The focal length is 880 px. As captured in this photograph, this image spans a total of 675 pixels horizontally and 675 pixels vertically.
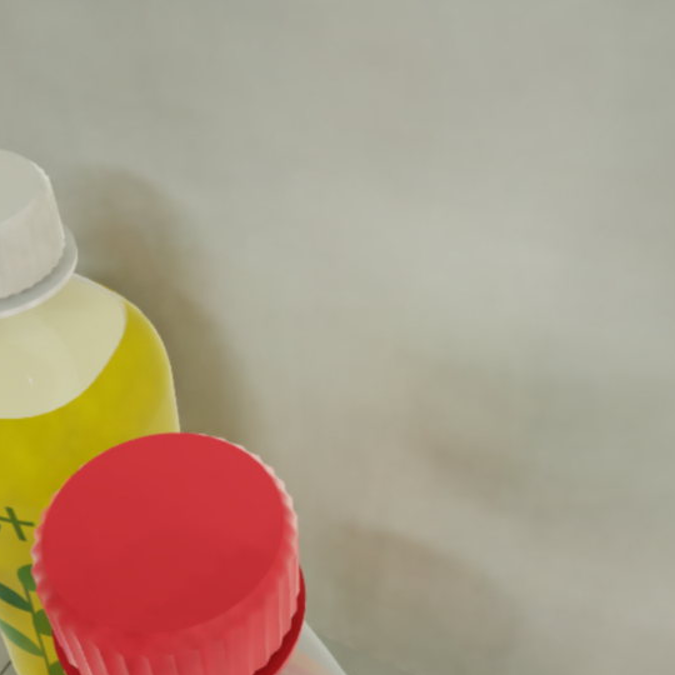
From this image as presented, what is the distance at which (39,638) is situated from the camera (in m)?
0.241

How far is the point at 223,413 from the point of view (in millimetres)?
264

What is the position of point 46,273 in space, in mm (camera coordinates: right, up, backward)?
(-56, 12, -174)

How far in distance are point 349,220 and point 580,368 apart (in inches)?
2.37

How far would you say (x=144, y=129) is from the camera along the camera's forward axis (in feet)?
0.670

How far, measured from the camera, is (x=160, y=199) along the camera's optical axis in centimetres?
21.7

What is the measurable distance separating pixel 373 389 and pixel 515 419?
0.124 ft

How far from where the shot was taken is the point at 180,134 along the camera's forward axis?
0.657 feet

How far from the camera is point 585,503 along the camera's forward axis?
0.220 metres

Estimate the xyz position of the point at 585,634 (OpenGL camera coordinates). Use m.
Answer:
(0.074, -0.089, -0.257)

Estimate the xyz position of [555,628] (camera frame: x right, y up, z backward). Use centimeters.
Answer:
(6.6, -8.8, -26.2)

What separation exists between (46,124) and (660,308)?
0.483 ft

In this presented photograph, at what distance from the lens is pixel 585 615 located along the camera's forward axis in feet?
0.823

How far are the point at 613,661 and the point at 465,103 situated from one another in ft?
0.593

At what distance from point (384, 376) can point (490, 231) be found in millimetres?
56

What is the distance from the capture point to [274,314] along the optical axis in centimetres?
22.5

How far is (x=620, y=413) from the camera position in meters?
0.196
